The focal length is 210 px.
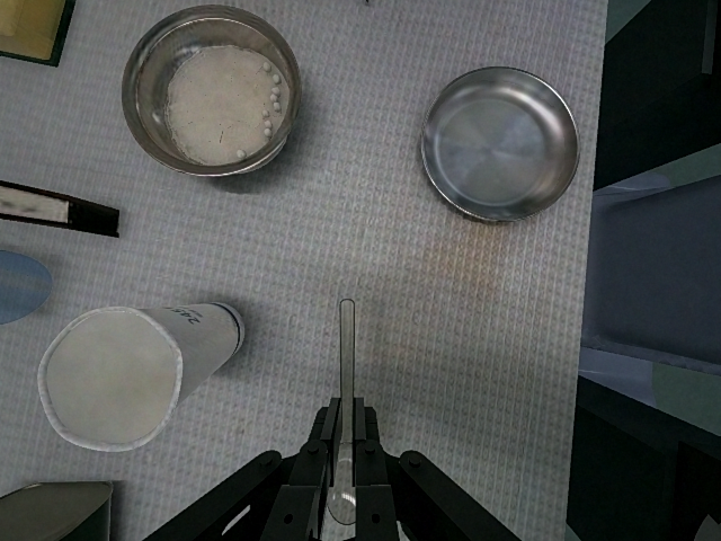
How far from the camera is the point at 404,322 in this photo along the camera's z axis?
0.619 ft

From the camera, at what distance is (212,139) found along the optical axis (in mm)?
174

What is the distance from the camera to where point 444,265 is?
0.627ft

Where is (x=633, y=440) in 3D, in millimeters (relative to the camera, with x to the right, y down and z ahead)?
(271, 168, 207)

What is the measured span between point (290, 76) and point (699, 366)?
22.19 inches

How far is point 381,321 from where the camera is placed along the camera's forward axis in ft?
0.619

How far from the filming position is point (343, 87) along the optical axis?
7.82 inches

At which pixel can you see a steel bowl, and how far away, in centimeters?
(148, 113), 16.5 centimeters

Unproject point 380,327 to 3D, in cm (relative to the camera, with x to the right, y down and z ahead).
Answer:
(1.8, 5.1, 18.8)

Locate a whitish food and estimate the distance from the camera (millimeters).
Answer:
(227, 106), 175 millimeters

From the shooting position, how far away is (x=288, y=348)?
188 mm

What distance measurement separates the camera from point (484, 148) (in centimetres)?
19.6

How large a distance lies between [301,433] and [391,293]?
14.7cm

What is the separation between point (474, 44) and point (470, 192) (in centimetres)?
14.5

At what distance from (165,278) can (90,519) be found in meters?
0.185

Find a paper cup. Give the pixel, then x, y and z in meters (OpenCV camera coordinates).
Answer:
(101, 375), at (-0.162, 0.066, 0.131)

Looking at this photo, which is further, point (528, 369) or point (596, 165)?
point (596, 165)

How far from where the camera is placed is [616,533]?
208mm

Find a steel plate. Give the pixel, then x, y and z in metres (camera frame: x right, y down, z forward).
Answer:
(482,145), at (0.115, -0.117, 0.196)

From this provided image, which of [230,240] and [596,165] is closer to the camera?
[230,240]

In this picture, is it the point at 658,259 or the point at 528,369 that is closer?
the point at 528,369
